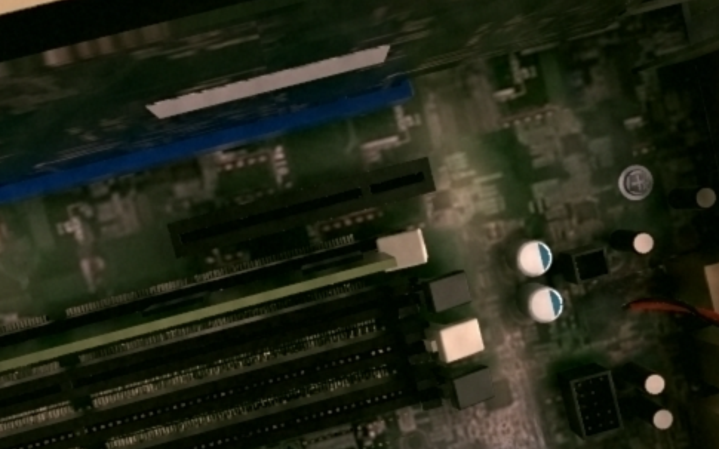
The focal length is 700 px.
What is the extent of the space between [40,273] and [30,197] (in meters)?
0.017

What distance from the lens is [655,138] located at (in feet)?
0.535

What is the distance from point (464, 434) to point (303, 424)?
3.8 centimetres

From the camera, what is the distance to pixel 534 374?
0.162m

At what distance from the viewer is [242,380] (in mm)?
150

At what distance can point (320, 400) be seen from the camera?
15.1 cm

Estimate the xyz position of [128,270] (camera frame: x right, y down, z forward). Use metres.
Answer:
(-0.051, 0.010, 0.154)

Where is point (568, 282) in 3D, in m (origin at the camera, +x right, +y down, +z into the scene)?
(0.048, 0.013, 0.162)

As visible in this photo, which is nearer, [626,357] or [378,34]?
[378,34]

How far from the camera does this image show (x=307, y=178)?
0.513 ft

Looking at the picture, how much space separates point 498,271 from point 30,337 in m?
0.103

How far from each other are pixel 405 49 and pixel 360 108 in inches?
1.08

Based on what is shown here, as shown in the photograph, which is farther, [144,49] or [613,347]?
[613,347]

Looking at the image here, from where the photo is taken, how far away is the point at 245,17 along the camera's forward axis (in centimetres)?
8.3

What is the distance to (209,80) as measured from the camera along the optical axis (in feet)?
0.349

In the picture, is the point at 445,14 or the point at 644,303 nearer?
the point at 445,14

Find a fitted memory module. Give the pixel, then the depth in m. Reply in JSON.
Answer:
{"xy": [174, 317], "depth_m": 0.122}

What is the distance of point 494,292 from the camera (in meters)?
0.161
